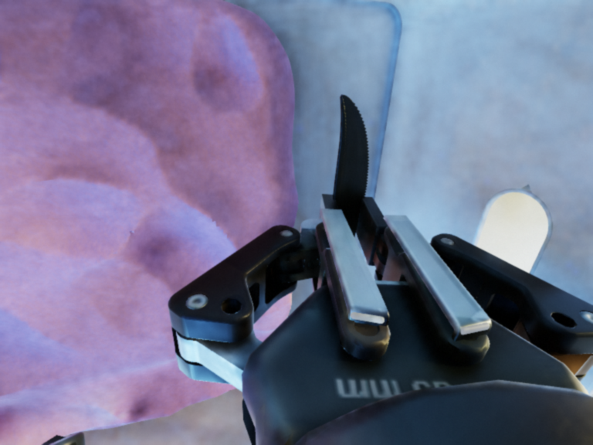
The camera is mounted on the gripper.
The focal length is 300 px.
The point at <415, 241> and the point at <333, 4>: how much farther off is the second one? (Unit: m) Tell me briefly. Roughly 0.067 m.
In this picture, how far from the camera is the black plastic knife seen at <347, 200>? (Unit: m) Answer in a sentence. That's 0.161 m.
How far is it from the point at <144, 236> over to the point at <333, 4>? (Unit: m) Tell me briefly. 0.162 m
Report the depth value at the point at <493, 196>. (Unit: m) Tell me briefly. About 0.143 m.
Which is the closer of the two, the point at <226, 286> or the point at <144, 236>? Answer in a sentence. The point at <226, 286> is the nearer one.
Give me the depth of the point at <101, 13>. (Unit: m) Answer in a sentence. It's 0.101 m away.
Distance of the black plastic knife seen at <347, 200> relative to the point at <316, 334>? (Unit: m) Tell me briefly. roughly 0.094 m
